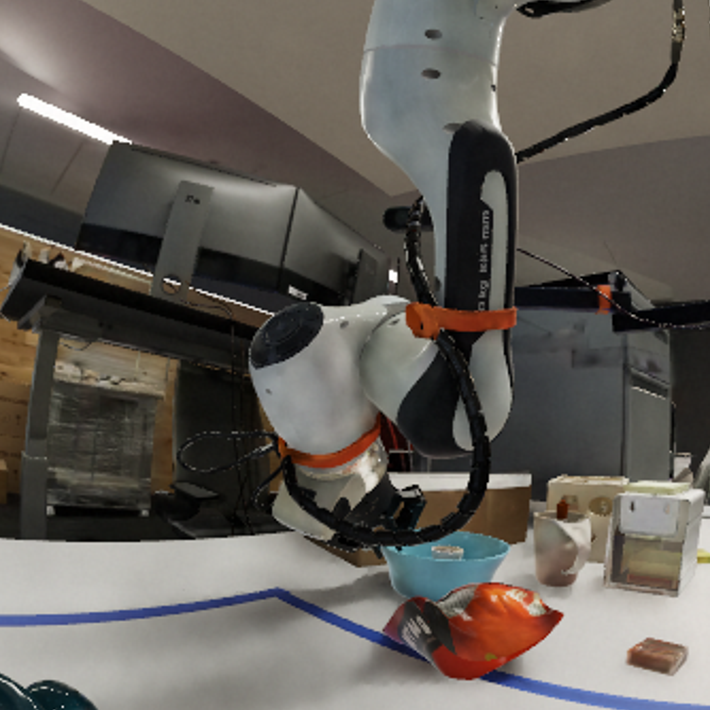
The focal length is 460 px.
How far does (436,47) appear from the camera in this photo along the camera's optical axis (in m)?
0.27

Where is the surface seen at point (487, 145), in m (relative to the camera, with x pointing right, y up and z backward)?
(0.084, 0.138, -0.270)

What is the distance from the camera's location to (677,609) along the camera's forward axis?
1.306 ft

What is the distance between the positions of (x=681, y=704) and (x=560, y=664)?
0.409 feet

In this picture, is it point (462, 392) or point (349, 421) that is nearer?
point (462, 392)

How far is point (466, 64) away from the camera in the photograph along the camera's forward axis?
0.888 feet

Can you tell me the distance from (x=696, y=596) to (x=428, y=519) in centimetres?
43.6

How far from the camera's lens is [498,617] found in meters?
0.33

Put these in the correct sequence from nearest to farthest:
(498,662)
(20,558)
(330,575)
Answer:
(498,662) < (20,558) < (330,575)

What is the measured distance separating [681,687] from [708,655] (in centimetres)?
7.6

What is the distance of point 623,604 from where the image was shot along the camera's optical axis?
0.44 metres

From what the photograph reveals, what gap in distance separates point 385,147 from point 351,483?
284mm

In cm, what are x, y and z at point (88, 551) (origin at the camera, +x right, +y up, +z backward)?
(-37.0, -26.2, -51.6)

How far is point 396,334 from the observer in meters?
0.37

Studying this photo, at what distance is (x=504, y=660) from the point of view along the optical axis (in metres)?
0.31

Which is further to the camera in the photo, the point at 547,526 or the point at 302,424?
the point at 547,526

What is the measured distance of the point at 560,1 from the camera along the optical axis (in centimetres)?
26.3

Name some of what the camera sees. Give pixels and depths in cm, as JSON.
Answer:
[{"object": "plastic box", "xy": [640, 528], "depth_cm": 49.5}, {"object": "small brown packet", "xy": [655, 655], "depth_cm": 27.8}, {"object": "red snack bag", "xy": [492, 636], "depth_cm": 31.9}]
